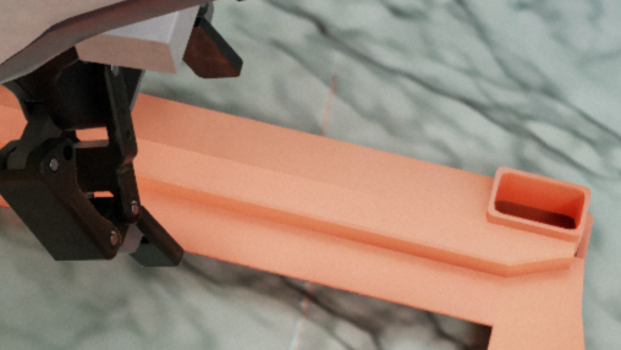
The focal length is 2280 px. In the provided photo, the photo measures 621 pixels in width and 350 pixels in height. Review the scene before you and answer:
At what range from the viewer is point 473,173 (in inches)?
37.86

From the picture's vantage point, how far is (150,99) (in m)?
0.97

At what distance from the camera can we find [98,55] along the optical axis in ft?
2.56

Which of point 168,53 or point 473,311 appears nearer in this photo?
point 168,53

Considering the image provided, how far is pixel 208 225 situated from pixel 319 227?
47 mm

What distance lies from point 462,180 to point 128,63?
8.74 inches

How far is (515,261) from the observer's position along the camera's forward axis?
0.94 meters

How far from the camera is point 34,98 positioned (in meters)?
0.86

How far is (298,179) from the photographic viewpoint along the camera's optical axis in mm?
954

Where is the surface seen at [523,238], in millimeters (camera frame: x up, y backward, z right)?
(-26, -947, 89)

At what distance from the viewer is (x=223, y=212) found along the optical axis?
0.96m

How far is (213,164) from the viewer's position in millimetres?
955

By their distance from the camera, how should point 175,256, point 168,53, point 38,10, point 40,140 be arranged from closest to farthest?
point 38,10, point 168,53, point 40,140, point 175,256

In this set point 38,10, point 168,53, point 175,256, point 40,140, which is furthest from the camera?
point 175,256

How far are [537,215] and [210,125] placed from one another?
0.14m

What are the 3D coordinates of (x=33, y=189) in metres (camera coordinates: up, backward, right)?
(-0.005, -0.855, -0.104)

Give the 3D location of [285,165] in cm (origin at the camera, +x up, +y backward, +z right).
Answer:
(0.4, -95.7, -1.1)

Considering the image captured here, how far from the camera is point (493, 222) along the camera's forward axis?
949 mm

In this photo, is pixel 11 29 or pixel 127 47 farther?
pixel 127 47

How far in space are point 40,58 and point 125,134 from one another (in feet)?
0.70

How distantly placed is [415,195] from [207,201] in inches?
3.43

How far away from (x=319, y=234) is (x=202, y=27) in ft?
0.33

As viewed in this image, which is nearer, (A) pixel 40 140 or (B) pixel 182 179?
(A) pixel 40 140
